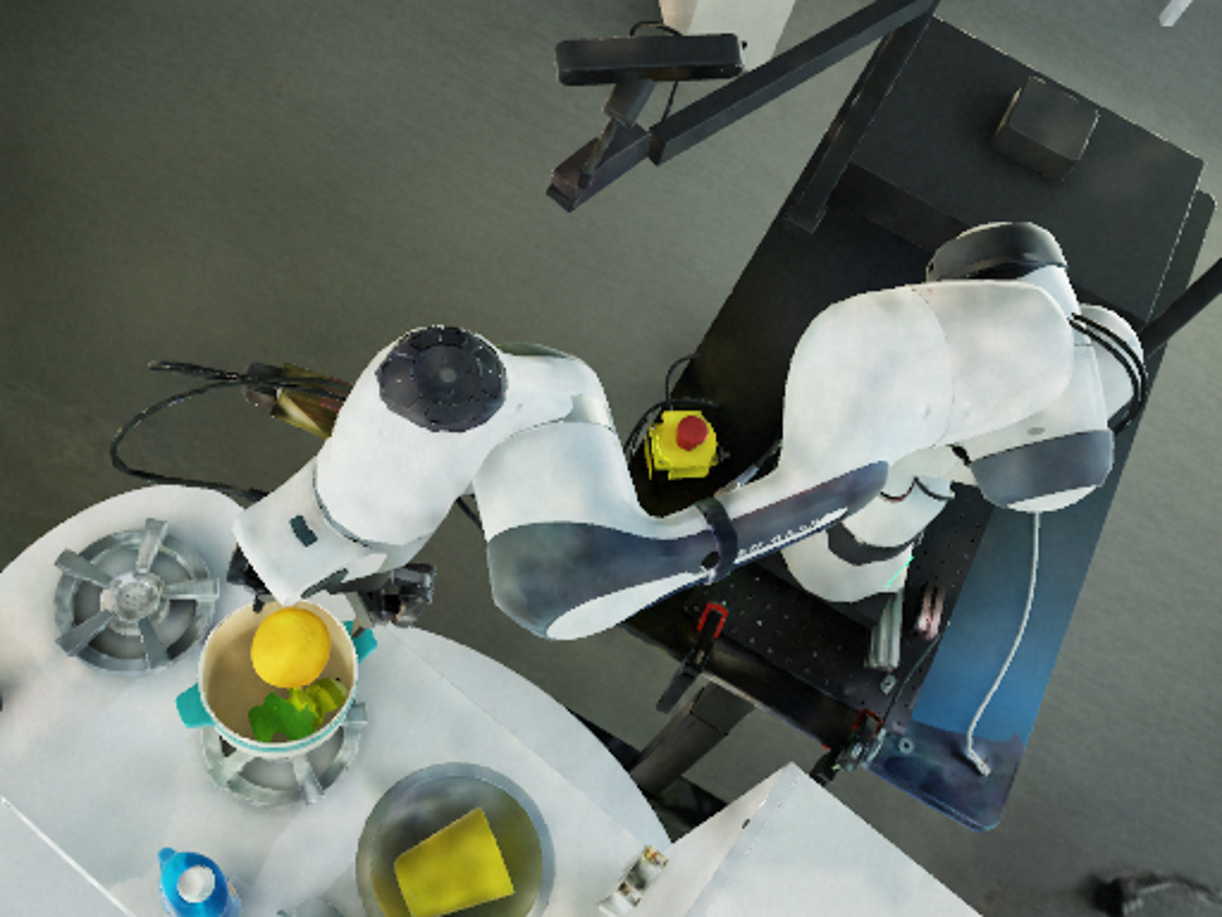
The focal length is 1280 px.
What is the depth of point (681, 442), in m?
1.59
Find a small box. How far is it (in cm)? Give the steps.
Position in the image: (1044, 146)
Opposite edges: (1007, 109), (1083, 150)
Size in the image = √((1083 − 1007)² + (150 − 109)²) = 86 px
Physical size ≈ 12.4 cm
Distance = focal length × physical size ÷ size in the image = 1280 × 12.4 ÷ 86 = 184.6 cm
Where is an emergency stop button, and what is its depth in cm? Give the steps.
Position in the image: (674, 450)
Opposite edges: (644, 448), (715, 443)
Size in the image = √((715 − 644)² + (448 − 443)²) = 71 px
Physical size ≈ 9.0 cm
Distance = focal length × physical size ÷ size in the image = 1280 × 9.0 ÷ 71 = 162.3 cm
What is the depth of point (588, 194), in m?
1.25
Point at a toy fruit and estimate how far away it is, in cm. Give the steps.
Position in the image: (297, 641)
Opposite edges: (252, 647), (328, 647)
Size in the image = 328 − 252 = 76 px
Physical size ≈ 5.9 cm
Distance = focal length × physical size ÷ size in the image = 1280 × 5.9 ÷ 76 = 99.4 cm
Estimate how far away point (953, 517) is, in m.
1.68
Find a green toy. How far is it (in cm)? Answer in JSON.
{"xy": [304, 708], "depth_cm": 102.4}
